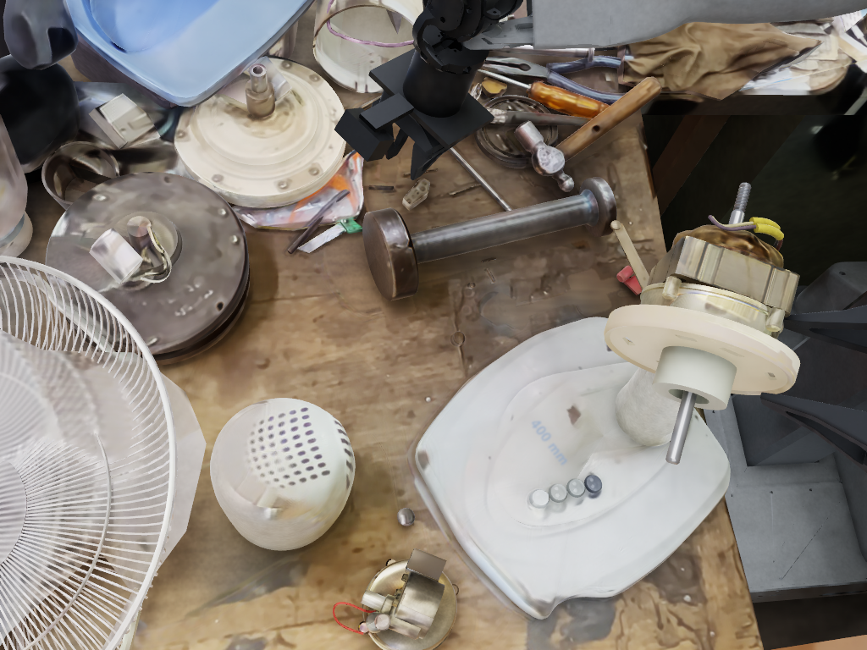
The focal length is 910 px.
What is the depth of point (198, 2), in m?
0.87
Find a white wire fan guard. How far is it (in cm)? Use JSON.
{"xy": [13, 497], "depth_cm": 73.5}
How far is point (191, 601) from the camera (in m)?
0.77
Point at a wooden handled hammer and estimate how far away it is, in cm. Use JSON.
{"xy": [555, 160], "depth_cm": 94.9}
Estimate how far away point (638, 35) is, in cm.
71.4
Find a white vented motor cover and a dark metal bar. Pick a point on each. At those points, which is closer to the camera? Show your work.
White vented motor cover: pixel (304, 482), depth ~ 67.4 cm
Dark metal bar: pixel (394, 283), depth ~ 83.8 cm
Comparison: 67.4 < 83.8
Closer to the camera: white vented motor cover
